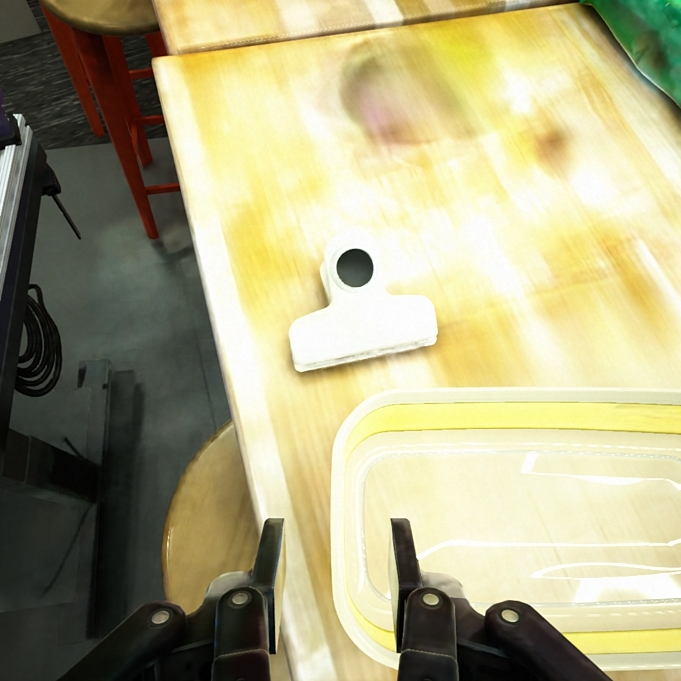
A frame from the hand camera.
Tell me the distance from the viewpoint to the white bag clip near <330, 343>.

28.6 cm

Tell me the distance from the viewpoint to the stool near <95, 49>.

94.8 cm

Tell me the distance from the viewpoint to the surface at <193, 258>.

144.2 cm

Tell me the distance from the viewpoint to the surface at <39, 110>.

162.1 cm

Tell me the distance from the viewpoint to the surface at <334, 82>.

40.6 cm

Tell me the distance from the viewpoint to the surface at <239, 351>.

30.4 cm

